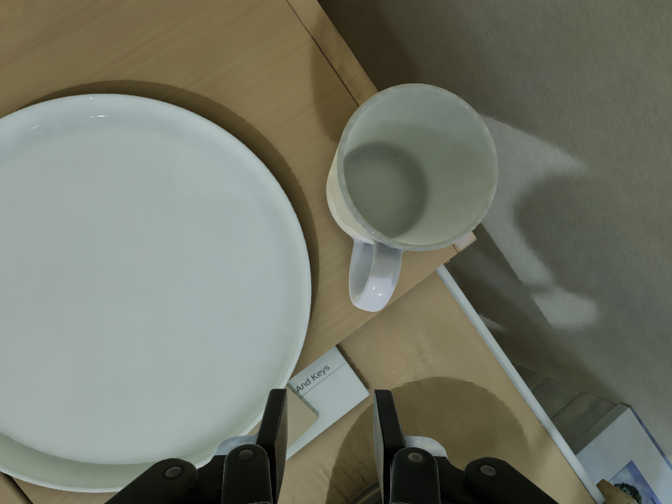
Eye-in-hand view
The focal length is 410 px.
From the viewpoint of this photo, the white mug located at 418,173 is 312 millimeters away.
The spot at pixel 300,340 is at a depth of 288 millimeters.
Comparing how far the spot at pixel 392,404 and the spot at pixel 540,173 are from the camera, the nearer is the spot at pixel 392,404.
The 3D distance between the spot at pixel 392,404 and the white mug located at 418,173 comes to 207 millimeters.
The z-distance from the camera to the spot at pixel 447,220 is 260 millimeters.
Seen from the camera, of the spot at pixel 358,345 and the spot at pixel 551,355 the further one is the spot at pixel 551,355.
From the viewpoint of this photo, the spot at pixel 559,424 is 536 millimeters away.
